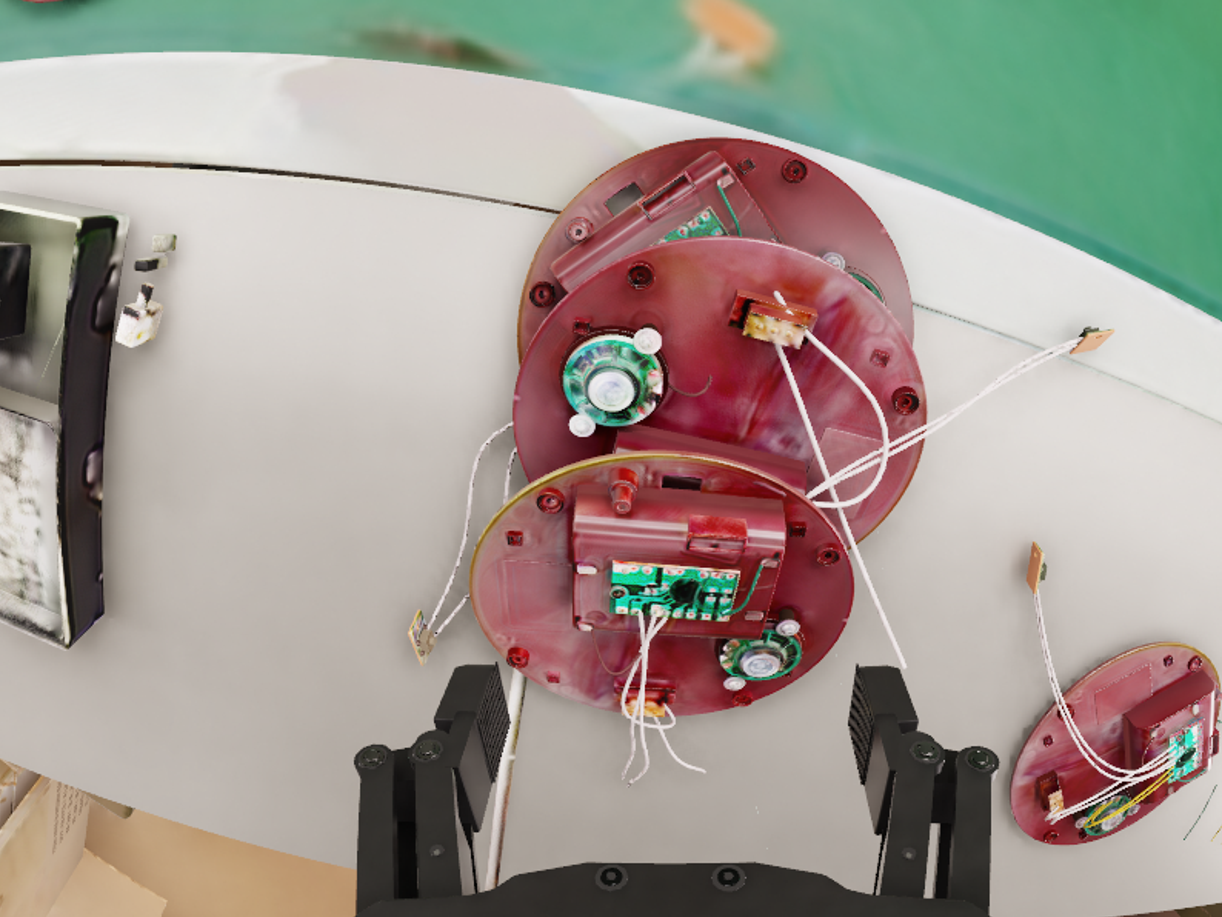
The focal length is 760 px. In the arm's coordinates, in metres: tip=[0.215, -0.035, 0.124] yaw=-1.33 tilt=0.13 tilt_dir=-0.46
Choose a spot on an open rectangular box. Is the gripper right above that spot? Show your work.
Open rectangular box: at (30, 331)
Going straight down, the gripper lands at: (663, 565)
Error right in the picture ≈ -0.231 m
Error up in the picture ≈ 0.081 m
Picture right, in the arm's axes = (cos(yaw), sin(yaw)) = (cos(-1.33), sin(-1.33)) = (0.238, -0.971)
Picture up, in the arm's axes = (-sin(yaw), cos(yaw)) = (0.971, 0.238)
Move = error right · picture right + error up · picture up = -0.231 · (0.238, -0.971) + 0.081 · (0.971, 0.238) = (0.024, 0.244) m
Goal = tip + move = (0.215, -0.035) + (0.024, 0.244) = (0.239, 0.209) m
Length of the move = √(0.024² + 0.244²) = 0.245 m
Lined up (within 0.02 m)? 0.245 ≥ 0.02, so no
